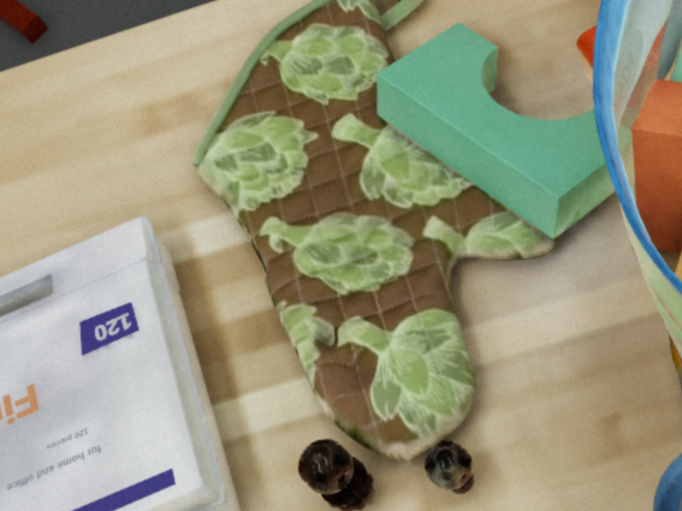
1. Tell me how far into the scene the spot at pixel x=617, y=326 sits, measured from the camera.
around 33 inches
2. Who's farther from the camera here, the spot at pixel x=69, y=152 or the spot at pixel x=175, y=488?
the spot at pixel x=69, y=152
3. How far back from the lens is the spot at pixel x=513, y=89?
around 37 inches
